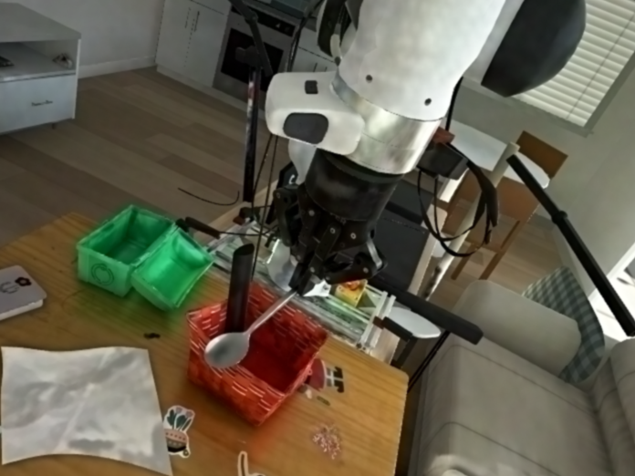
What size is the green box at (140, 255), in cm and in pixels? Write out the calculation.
Physical span ≈ 16.3 cm
Edge pixels: (89, 234), (197, 279)
Span in the image = √((197 - 89)² + (279 - 234)²) = 117 px
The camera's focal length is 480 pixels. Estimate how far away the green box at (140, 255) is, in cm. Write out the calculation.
Distance from the camera = focal length · physical span / span in the image = 480 · 16.3 / 117 = 66.9 cm
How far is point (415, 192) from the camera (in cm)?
195.4
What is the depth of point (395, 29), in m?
0.297
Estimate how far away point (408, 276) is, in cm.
137.9
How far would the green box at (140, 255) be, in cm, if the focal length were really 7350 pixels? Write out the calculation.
Distance from the camera = focal length · physical span / span in the image = 7350 · 16.3 / 117 = 1024.0 cm
